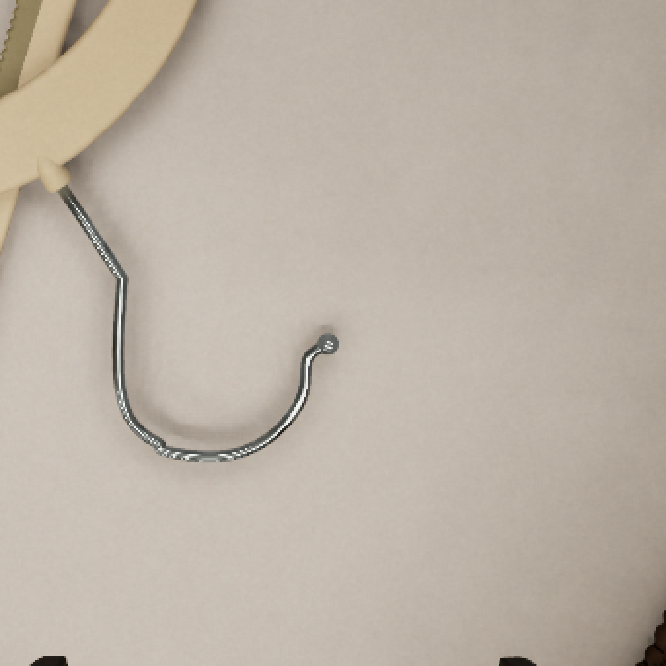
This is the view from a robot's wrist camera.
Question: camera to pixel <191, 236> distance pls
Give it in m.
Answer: 0.266

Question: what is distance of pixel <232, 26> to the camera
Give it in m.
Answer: 0.249

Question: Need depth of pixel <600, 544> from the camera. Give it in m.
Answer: 0.302

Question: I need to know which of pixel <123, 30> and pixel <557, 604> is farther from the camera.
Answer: pixel <557, 604>

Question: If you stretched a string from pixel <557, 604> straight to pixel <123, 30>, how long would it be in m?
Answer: 0.182

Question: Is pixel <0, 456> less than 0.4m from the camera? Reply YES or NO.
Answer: YES

